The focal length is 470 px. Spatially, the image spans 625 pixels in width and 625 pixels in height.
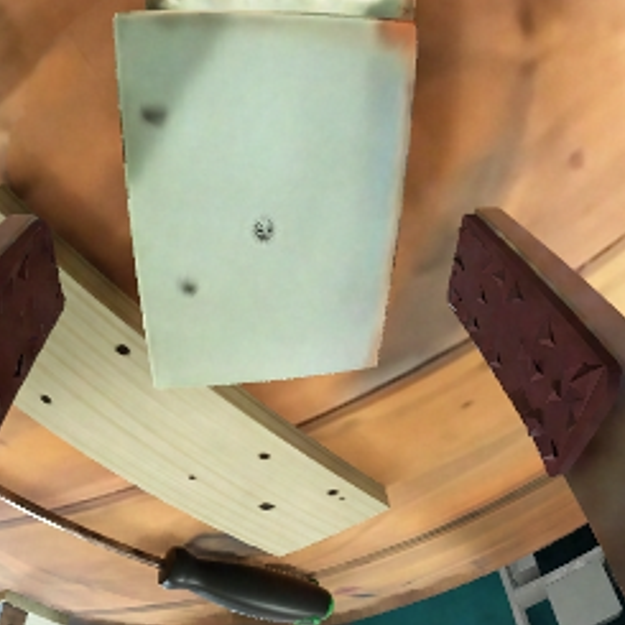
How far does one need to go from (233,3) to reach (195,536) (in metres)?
0.215

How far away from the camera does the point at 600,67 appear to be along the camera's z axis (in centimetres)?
10.3

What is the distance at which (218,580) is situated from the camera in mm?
200

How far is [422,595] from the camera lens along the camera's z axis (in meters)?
0.285

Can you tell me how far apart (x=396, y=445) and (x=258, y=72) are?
0.480 feet

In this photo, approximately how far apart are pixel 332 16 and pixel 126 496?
0.191m

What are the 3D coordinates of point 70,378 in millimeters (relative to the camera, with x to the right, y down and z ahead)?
(-70, 22, 127)

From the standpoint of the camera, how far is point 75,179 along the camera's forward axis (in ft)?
0.343

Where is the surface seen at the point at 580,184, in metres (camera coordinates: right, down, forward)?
(0.081, -0.033, 0.123)

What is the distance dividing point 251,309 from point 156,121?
4.0 cm

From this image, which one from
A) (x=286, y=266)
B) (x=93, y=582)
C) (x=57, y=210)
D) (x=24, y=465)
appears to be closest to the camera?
(x=286, y=266)

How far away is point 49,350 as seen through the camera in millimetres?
120

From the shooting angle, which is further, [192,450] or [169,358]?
[192,450]

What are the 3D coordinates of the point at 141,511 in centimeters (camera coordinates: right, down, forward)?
(-7.1, 9.1, 19.0)

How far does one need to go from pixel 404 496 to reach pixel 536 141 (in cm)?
15.3

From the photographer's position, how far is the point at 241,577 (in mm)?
205

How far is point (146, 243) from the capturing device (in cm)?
8.0

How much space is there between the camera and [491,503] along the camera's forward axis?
0.714 feet

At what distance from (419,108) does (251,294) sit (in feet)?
0.201

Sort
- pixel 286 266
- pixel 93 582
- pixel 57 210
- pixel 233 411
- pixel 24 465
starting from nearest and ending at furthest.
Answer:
pixel 286 266 < pixel 57 210 < pixel 233 411 < pixel 24 465 < pixel 93 582

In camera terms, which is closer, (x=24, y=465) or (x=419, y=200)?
(x=419, y=200)

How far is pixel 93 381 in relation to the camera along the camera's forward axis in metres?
0.128

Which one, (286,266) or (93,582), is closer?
(286,266)
